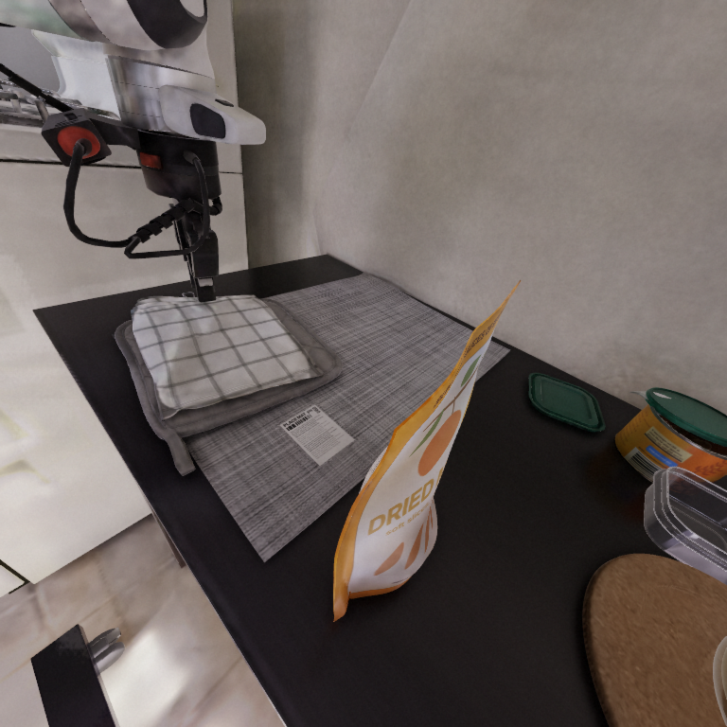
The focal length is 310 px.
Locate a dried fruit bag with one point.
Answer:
(385, 504)

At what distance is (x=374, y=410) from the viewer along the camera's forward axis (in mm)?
337

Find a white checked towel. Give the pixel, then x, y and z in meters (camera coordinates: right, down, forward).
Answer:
(210, 342), at (-0.180, -0.025, 0.360)

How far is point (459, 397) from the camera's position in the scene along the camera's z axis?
0.130 m

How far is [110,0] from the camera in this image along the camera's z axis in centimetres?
18.1

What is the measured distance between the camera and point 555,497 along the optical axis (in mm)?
288

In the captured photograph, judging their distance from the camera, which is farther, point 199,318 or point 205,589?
point 199,318

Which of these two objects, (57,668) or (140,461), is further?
(57,668)

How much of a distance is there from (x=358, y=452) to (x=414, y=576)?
4.23 inches

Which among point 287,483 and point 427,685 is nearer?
point 427,685

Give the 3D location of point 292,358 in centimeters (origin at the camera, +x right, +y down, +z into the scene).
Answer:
(-8.3, -0.6, 36.0)

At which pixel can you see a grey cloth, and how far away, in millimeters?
(313, 346), 397 millimeters

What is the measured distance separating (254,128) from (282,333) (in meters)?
0.215

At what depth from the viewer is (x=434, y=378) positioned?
0.402 metres

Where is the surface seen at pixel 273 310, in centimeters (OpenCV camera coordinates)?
(-13.2, -7.8, 44.8)

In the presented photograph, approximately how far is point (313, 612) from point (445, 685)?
8.5 cm

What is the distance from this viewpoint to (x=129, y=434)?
0.878ft

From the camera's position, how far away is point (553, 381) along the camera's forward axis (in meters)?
0.431

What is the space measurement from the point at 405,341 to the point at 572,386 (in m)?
0.243

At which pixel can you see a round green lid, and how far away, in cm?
(711, 427), 30.1 cm

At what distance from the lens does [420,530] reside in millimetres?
172
